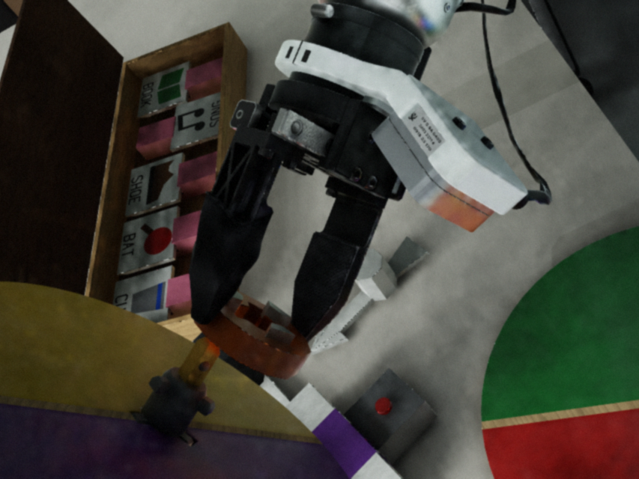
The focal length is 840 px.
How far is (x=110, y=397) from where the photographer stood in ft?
1.11

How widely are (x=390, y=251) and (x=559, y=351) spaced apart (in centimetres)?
13.1

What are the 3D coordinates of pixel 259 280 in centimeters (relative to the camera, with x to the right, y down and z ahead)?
(-4.0, 2.7, 55.8)

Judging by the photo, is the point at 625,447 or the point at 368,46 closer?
the point at 368,46

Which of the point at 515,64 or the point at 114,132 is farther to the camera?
the point at 114,132

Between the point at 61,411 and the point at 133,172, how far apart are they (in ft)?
1.18

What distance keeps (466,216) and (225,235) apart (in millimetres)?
91

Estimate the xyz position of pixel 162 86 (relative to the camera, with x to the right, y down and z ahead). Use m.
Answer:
(-0.129, -0.126, 0.692)

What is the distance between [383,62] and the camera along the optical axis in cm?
33.5

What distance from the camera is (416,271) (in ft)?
1.67

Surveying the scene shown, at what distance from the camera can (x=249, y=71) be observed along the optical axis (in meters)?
0.69

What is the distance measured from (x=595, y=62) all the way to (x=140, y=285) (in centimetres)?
121.7

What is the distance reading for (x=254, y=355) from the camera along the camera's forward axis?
331 millimetres

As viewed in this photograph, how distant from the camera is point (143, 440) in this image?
0.32 meters

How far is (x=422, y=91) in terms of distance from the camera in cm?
29.6

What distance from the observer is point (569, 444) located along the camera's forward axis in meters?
0.41

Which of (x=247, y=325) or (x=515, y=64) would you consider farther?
(x=515, y=64)
